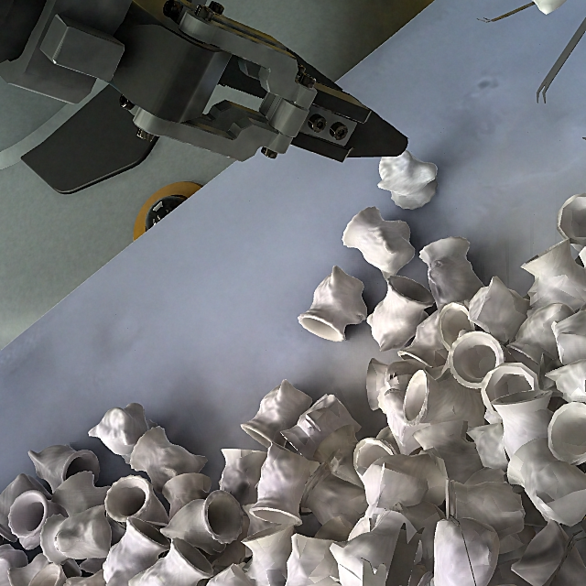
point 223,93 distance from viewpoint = 95.9 centimetres
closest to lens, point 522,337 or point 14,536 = point 522,337
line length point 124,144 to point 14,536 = 38.7 centimetres
